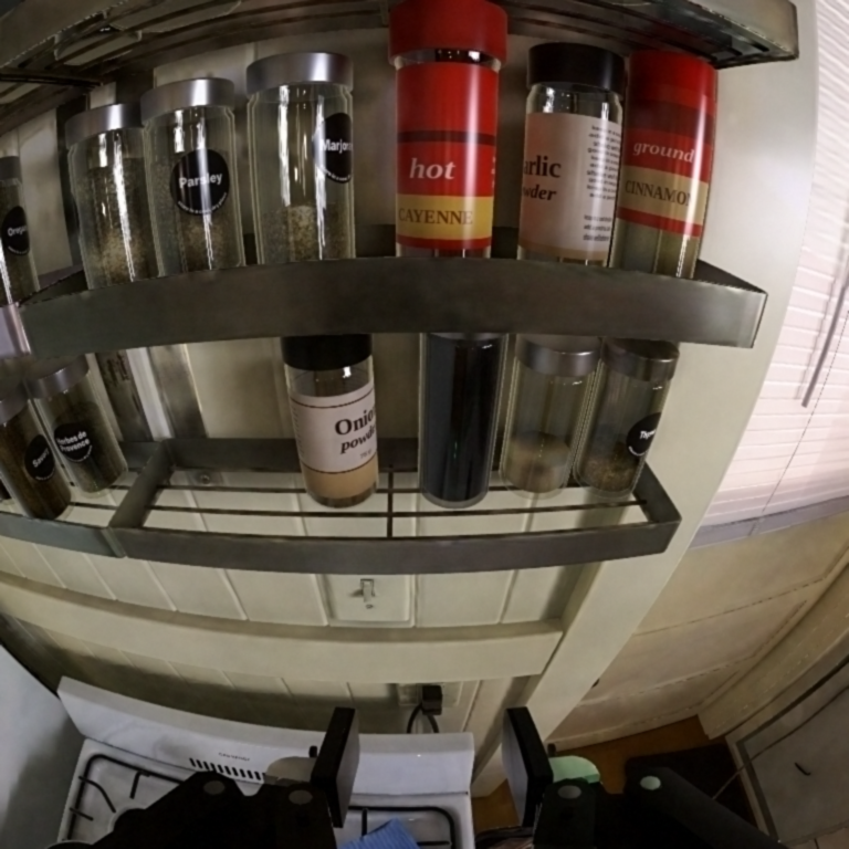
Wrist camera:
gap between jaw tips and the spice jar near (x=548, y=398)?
5.9 inches from the fingertips.
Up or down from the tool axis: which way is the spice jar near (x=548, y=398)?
In the tool frame, pointing straight at the spice jar near (x=548, y=398) requires the gripper to move up.
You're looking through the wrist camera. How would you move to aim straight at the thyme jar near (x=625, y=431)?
4.1 inches to the right and 3.9 inches up in the gripper frame.
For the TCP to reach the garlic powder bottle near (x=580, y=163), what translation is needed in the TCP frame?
Should be 2.3 inches to the right, 7.9 inches up and 0.5 inches forward.
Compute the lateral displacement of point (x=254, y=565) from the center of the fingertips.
Should be 3.4 inches to the left.
